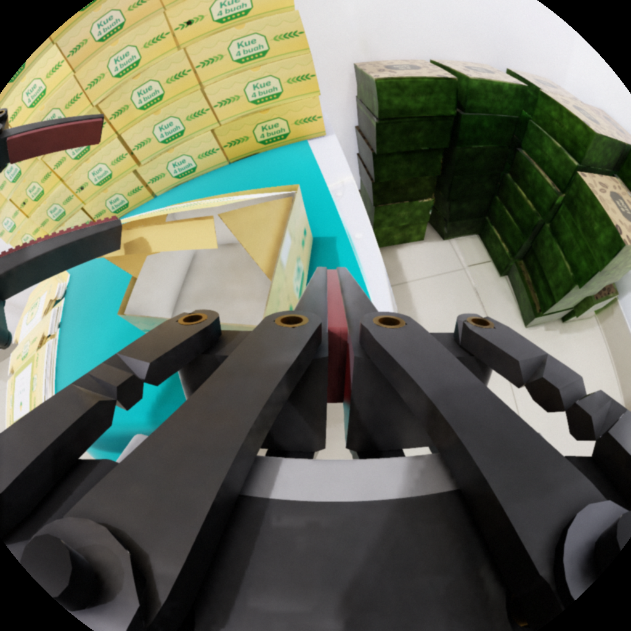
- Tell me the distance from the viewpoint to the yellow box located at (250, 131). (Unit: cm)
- Around 31.1 cm
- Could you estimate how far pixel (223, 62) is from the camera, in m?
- Around 0.212 m
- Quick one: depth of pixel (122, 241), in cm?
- Around 11.8 cm
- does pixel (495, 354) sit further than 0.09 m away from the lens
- Nope
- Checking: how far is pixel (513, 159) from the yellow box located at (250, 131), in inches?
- Around 20.0 in
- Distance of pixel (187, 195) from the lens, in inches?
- Around 13.5 in
